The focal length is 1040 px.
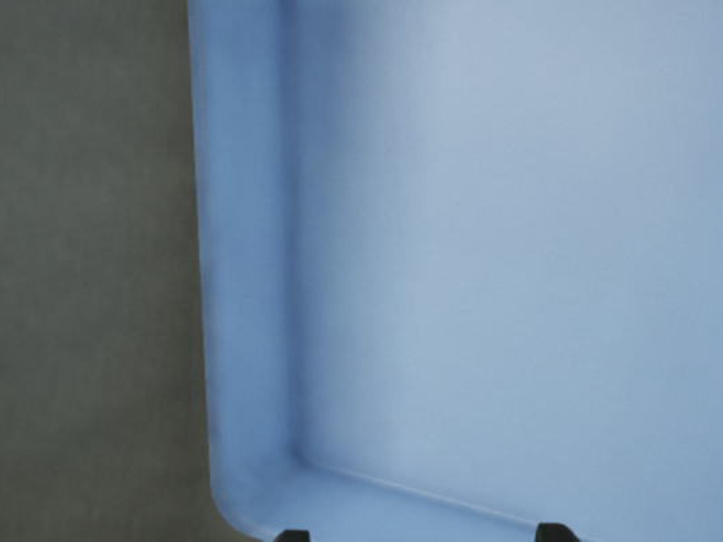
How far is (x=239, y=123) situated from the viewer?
0.342m

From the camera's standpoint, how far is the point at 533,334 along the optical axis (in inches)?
12.89

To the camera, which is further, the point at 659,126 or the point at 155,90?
the point at 155,90

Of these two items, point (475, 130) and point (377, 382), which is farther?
point (377, 382)

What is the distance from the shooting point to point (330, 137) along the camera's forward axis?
13.66 inches

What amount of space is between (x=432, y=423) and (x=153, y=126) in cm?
14.1

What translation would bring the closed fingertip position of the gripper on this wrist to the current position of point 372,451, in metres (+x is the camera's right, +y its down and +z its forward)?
(-0.003, 0.032, 0.259)

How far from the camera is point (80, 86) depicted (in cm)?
32.9

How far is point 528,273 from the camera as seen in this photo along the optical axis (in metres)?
0.323

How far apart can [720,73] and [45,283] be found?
0.709ft

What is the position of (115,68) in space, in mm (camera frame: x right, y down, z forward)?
(-80, -66, 340)

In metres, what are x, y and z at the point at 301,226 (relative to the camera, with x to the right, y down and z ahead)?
(-0.021, -0.015, 0.362)

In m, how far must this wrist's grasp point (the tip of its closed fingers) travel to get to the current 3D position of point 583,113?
0.212

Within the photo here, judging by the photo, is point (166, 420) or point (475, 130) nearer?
point (475, 130)

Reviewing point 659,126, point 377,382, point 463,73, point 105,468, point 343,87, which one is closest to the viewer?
point 659,126

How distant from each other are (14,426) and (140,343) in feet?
0.195

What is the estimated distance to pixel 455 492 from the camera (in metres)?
0.358

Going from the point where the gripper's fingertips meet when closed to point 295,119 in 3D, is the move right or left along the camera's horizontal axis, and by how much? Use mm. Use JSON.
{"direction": "left", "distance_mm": 29}

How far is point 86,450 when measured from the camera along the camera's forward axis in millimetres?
375

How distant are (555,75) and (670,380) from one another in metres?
0.097

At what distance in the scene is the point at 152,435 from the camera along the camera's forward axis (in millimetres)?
407

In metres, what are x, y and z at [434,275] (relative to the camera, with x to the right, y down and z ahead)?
(0.024, 0.002, 0.340)

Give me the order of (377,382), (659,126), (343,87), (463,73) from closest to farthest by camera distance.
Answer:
(659,126) → (463,73) → (343,87) → (377,382)

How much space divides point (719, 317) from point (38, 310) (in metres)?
0.212

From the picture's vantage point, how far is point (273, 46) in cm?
34.3

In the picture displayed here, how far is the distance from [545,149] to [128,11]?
142 millimetres

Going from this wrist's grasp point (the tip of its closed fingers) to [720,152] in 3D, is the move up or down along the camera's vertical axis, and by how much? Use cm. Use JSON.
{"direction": "up", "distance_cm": 6.6}
